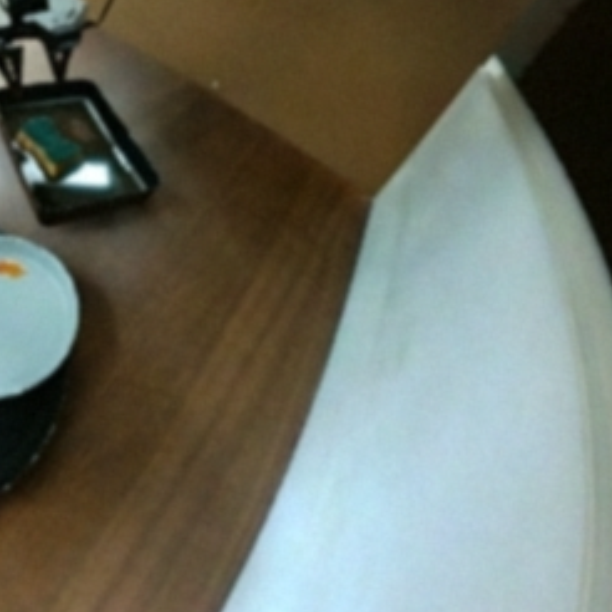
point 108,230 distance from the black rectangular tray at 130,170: 12 cm.
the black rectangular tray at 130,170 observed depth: 58 cm.
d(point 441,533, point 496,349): 14 cm.
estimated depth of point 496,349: 32 cm.
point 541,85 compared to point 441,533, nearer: Point 441,533.
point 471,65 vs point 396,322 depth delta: 17 cm.
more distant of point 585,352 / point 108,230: Point 108,230.
